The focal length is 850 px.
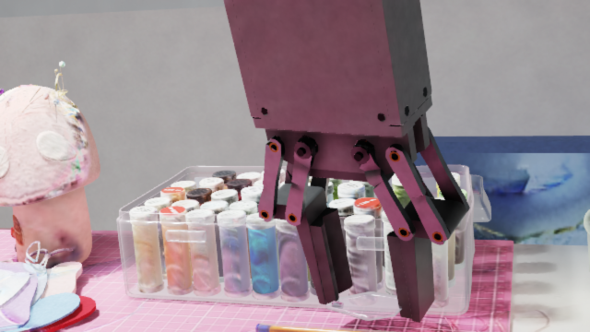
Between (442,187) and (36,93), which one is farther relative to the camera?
(36,93)

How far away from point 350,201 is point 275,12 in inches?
7.43

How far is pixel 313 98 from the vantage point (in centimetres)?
43.1

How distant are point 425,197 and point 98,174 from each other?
298 millimetres

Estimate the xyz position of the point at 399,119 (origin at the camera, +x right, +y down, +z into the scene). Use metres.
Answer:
(0.051, -0.023, 0.411)

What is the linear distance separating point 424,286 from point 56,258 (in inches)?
11.75

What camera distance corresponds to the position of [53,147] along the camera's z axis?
1.979 feet

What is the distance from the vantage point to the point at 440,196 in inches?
22.96

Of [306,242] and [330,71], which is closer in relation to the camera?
[330,71]

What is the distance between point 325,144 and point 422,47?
0.07 m

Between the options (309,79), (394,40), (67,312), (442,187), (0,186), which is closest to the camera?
(394,40)

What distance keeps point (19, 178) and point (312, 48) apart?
0.28m

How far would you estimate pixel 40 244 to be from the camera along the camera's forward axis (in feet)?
1.99

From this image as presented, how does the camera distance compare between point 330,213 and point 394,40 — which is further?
point 330,213

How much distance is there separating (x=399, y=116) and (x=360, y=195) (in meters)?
0.19

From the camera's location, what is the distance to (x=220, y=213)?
56.4 cm

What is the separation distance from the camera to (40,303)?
1.853 feet

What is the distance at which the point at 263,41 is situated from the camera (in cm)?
43.0

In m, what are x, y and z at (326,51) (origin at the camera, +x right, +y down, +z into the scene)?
(0.016, -0.056, 0.414)

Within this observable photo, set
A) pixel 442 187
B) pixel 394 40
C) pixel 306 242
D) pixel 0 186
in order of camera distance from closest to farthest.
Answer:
1. pixel 394 40
2. pixel 442 187
3. pixel 306 242
4. pixel 0 186

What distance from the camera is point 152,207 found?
582 mm

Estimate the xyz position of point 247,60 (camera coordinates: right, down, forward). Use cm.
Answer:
(-2.5, -5.5, 44.2)

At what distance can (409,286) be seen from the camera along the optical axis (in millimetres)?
471
